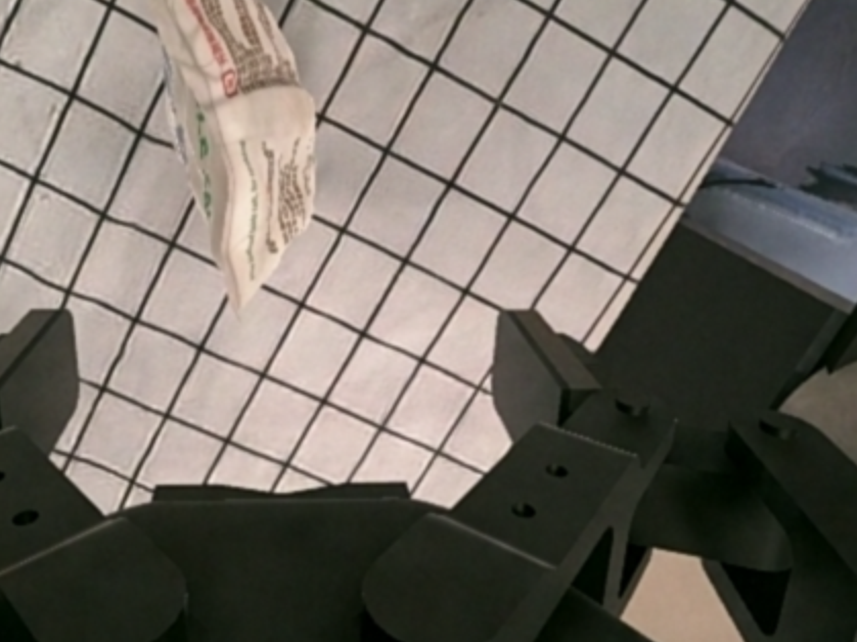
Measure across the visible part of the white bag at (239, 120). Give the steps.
True span ≈ 5.5 cm
Opposite edges: (173, 143), (310, 97)
Apparent span = √((310 - 173)² + (143 - 97)²) = 145 px
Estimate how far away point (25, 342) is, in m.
0.12
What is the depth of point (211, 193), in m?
0.24
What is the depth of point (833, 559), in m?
0.08
